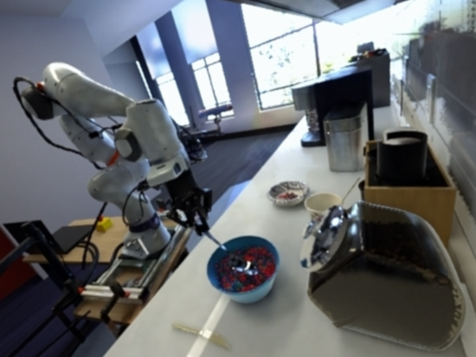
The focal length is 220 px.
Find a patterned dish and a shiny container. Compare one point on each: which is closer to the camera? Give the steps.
Patterned dish: at (290, 184), depth ≈ 84.3 cm
Shiny container: at (383, 246), depth ≈ 30.2 cm
Comparison: 30.2 < 84.3
Closer: shiny container
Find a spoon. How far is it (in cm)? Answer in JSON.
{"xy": [242, 268], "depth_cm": 49.6}
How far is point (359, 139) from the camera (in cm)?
79.0
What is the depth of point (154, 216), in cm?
88.8
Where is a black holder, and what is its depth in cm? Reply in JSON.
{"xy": [403, 168], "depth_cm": 37.2}
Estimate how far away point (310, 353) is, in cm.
36.8
